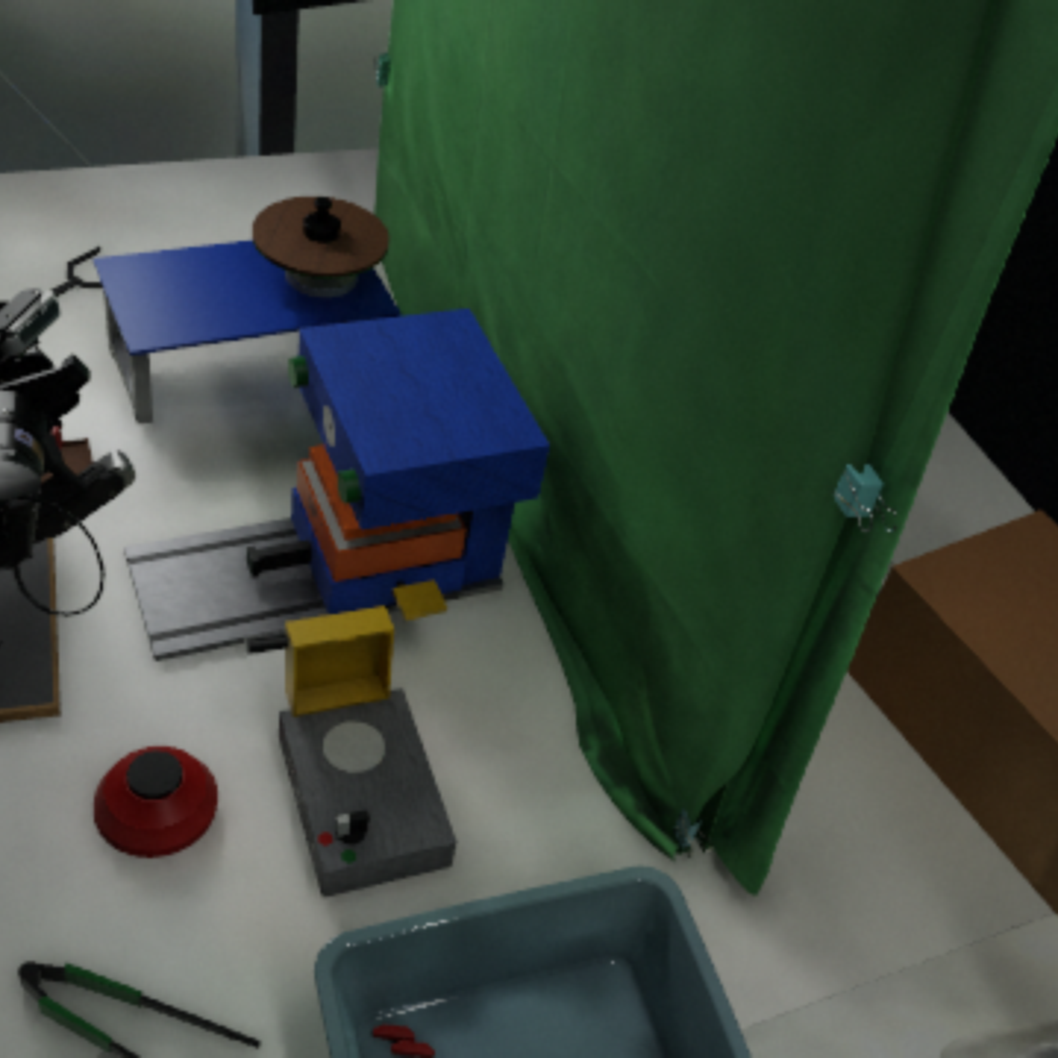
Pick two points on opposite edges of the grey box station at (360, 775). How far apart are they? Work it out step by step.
True size: about 24.2 cm
Opposite edges: (313, 617), (392, 881)
Size in the image = sqrt((392 - 313)^2 + (881 - 617)^2) = 276 px
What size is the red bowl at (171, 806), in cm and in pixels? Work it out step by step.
True size: about 10.3 cm
Opposite edges: (94, 797), (216, 797)
Size in the image = 216 - 94 = 122 px
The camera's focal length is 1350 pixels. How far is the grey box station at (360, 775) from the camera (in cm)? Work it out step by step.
Distance = focal length * true size / size in the image = 1350 * 24.2 / 276 = 118.4 cm
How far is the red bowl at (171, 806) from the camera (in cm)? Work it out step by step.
Distance = focal length * true size / size in the image = 1350 * 10.3 / 122 = 114.0 cm
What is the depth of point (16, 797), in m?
1.18
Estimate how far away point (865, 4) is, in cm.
83.8
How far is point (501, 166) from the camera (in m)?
1.41
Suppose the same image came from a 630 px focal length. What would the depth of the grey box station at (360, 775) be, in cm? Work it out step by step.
Distance = focal length * true size / size in the image = 630 * 24.2 / 276 = 55.2 cm
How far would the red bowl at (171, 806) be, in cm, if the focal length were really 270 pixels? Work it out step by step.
Distance = focal length * true size / size in the image = 270 * 10.3 / 122 = 22.8 cm
